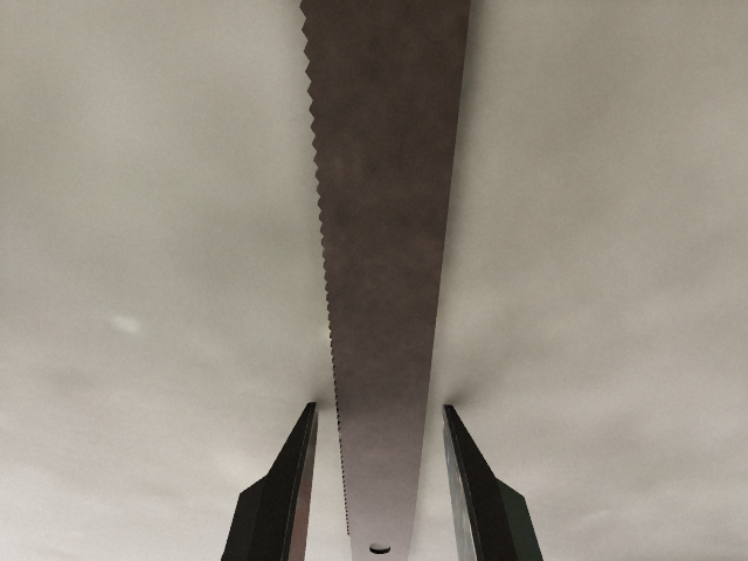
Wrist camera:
What is the forward (approach-axis) distance from the jaw tips to point column 360, row 559?
Options: 2.4 centimetres | 1.2 centimetres | 4.5 centimetres
1.2 centimetres
Tell me the horizontal and vertical moves to align the end effector with point column 360, row 559.
Options: 0.7 centimetres left, then 9.9 centimetres up | 0.7 centimetres left, then 9.9 centimetres down
0.7 centimetres left, then 9.9 centimetres down
aligned with point column 361, row 531 within 4 centimetres?
Options: Yes | No
No
